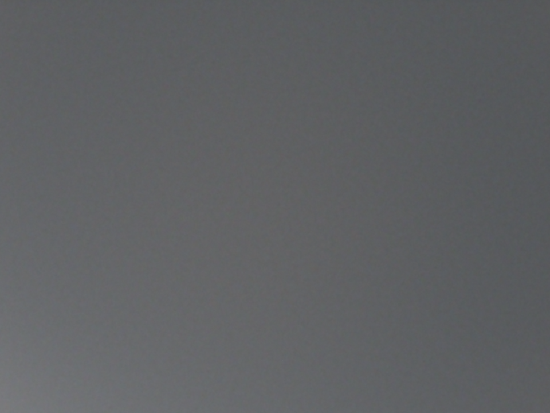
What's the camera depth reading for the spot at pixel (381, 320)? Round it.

~342 cm

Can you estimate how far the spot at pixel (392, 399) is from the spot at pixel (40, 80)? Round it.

~132 cm

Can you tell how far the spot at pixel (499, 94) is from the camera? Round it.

~285 cm

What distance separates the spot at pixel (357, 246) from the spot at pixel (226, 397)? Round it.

~83 cm

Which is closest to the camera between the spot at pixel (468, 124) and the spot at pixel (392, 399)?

The spot at pixel (468, 124)

